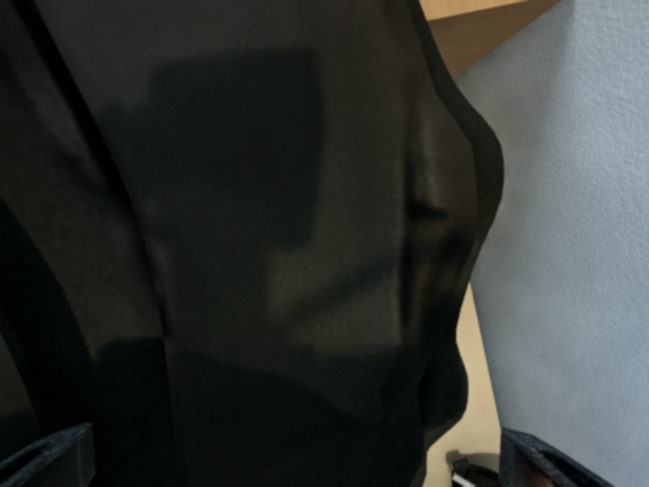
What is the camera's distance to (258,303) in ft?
0.301

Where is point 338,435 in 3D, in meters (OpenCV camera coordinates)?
(0.004, 0.060, 0.099)

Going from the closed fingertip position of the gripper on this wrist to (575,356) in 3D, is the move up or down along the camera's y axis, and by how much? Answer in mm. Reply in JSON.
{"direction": "down", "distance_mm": 43}

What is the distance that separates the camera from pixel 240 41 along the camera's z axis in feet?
0.253

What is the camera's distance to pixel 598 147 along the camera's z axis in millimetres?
221

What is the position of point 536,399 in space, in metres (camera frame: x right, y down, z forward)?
(0.217, 0.161, 0.344)

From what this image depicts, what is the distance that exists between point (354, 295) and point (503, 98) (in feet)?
0.901

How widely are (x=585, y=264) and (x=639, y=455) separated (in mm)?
149

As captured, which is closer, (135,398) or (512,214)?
(135,398)

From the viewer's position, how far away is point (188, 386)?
99mm

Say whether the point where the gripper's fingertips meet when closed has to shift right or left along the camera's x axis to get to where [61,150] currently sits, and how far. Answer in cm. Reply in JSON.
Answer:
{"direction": "left", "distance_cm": 7.8}

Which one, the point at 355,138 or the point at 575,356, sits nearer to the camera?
the point at 355,138

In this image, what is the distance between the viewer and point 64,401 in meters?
0.113

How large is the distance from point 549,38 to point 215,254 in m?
0.274

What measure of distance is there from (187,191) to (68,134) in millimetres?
48

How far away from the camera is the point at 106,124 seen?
0.090 m

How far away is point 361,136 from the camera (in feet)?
0.264

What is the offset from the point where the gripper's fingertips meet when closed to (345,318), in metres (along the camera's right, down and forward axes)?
(0.013, -0.031, 0.009)

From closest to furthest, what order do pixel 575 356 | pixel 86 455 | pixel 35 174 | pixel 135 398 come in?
pixel 86 455 → pixel 35 174 → pixel 135 398 → pixel 575 356

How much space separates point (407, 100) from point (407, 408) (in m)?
0.094

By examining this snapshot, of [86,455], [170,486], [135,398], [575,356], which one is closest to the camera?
[86,455]

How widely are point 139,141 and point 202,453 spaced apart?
9.9cm

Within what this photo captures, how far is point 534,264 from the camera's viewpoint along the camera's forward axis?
29.8cm

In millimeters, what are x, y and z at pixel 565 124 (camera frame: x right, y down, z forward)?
(169, -84, 237)

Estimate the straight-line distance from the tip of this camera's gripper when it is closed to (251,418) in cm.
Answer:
2.2

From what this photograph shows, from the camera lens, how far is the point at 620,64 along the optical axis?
0.648ft

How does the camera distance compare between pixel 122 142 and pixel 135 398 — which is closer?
pixel 122 142
